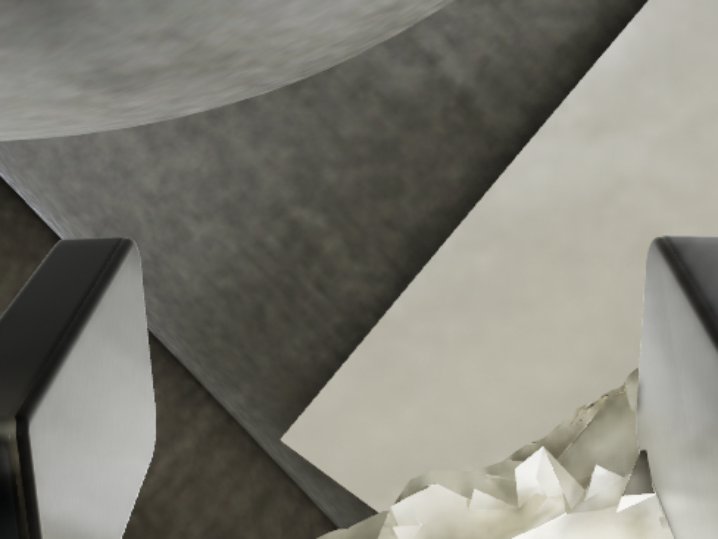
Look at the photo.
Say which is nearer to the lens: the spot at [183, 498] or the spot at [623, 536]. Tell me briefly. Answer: The closer one is the spot at [623, 536].
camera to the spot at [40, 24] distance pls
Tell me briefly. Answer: I'd say 9.6 centimeters.
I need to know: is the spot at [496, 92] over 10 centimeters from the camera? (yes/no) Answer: yes
